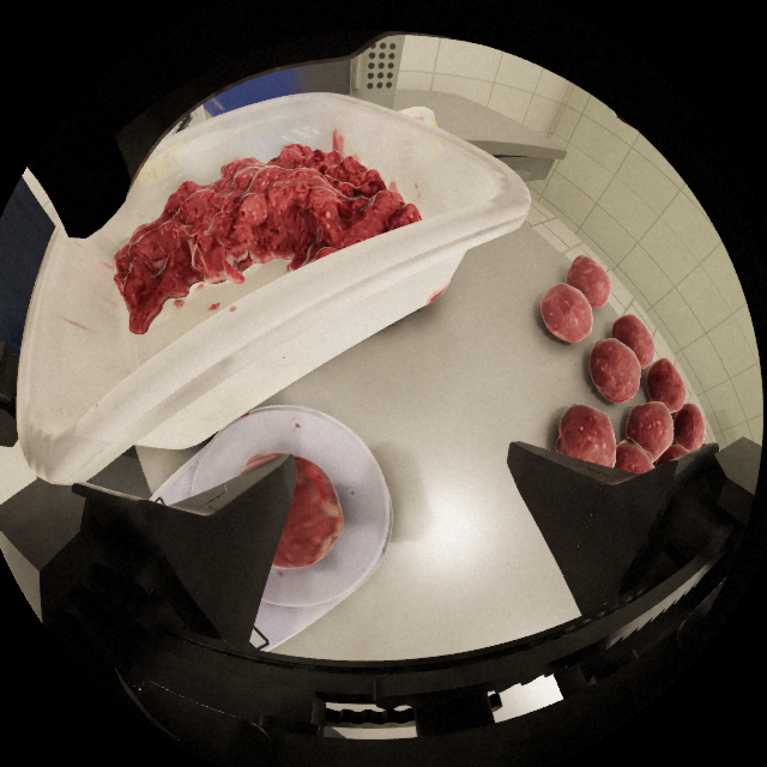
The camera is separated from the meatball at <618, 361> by 229 millimeters.
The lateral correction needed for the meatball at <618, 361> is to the right.
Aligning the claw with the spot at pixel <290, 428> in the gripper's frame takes 69 millimeters to the left and 18 millimeters down.
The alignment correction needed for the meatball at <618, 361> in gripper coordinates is 241 millimeters to the right and 24 millimeters up.
